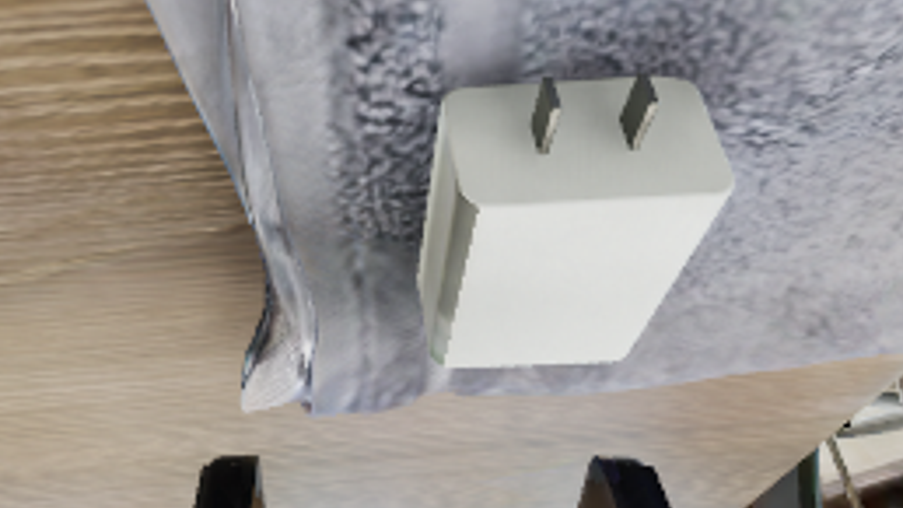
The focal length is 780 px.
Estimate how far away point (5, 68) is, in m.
0.133
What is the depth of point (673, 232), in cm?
11.0
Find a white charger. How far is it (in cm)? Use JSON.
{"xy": [558, 190], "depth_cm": 10.4}
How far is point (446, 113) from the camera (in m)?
0.112
